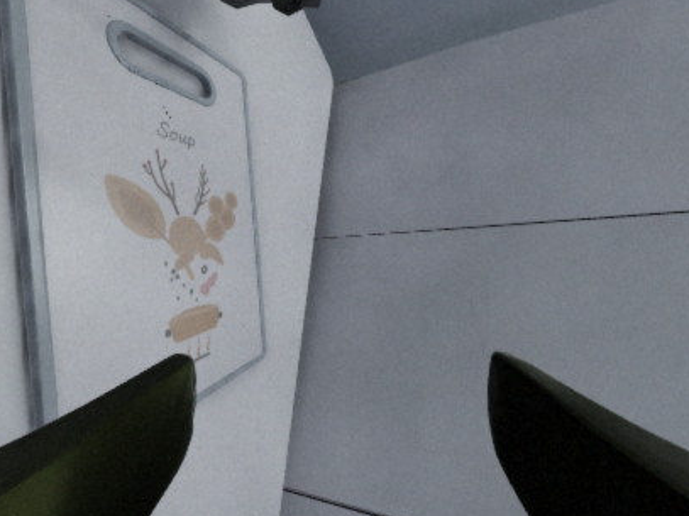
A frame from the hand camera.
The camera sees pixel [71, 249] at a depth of 20.5 centimetres.
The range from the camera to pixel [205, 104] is 31.1 centimetres.
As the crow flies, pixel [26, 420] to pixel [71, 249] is 10.6 centimetres.
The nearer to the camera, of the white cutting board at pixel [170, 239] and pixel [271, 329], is the white cutting board at pixel [170, 239].
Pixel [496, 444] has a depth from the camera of 8.0 centimetres.
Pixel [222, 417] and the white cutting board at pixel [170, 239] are 20.4 centimetres apart.
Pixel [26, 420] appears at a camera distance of 19.4 centimetres.
